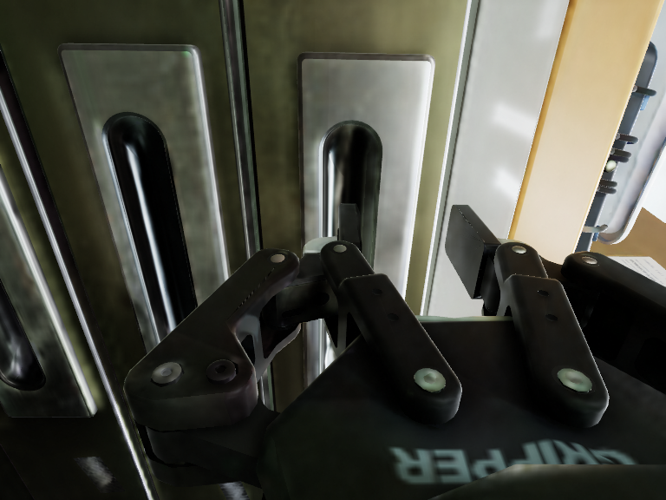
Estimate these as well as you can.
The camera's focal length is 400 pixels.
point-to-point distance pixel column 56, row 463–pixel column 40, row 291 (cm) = 15.1
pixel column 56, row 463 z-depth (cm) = 26.9
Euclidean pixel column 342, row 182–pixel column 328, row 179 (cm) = 0.9
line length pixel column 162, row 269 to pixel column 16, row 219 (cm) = 6.6
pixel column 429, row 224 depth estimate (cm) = 18.6
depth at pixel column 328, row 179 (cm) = 18.2
